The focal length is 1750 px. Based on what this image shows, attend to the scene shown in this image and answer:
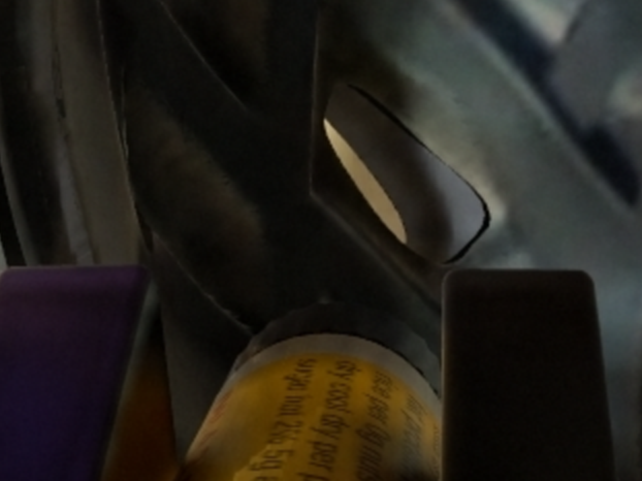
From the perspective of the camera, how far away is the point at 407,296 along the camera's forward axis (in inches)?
9.72

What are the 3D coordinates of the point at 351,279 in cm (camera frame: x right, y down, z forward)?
(0.4, 0.5, 23.9)

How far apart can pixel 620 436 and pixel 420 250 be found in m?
0.042

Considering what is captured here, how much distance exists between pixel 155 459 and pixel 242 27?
0.483 ft

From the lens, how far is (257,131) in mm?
225

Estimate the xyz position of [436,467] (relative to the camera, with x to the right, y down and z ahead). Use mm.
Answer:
(6, 12, 91)

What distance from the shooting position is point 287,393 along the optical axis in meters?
0.090

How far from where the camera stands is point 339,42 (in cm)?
23.9

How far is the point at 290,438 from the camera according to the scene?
0.082m

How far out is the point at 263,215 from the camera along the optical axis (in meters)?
0.225

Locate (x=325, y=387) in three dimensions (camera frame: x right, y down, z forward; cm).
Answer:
(0.0, 0.8, 9.2)

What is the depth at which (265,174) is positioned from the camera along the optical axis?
22.5 centimetres

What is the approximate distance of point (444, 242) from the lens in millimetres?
266

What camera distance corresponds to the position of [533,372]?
7.4 cm
